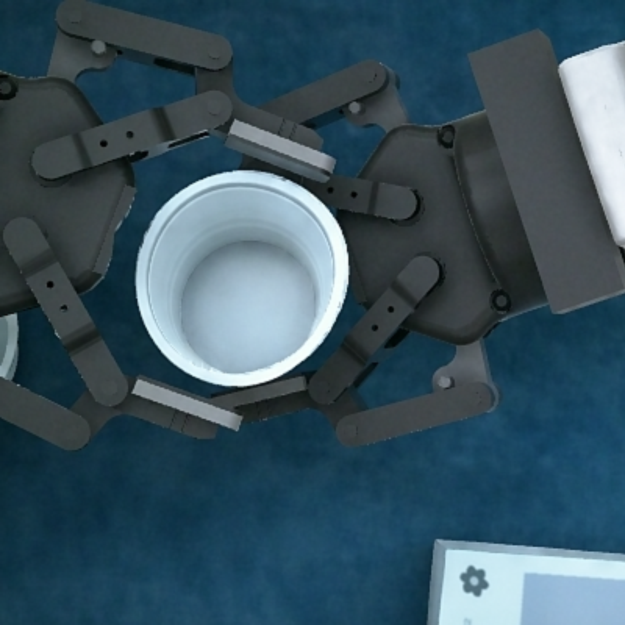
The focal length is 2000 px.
Would the white cup @ [227, 258] make it through a 40 millimeters-wide passage? Return a boolean.
False
How far into the scene is the white cup @ [227, 258], counting from the camera?
764 millimeters
